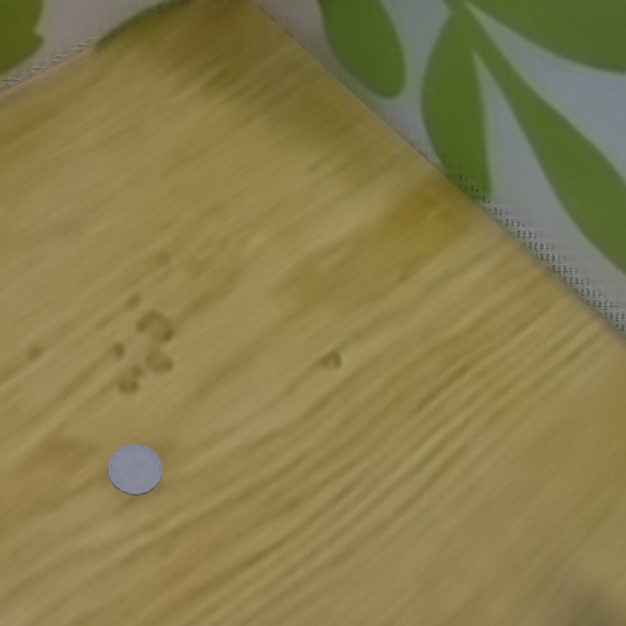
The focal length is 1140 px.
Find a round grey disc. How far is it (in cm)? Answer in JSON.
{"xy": [123, 471], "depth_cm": 41.0}
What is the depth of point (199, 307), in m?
0.455
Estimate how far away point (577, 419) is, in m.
0.465
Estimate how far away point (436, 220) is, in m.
0.503
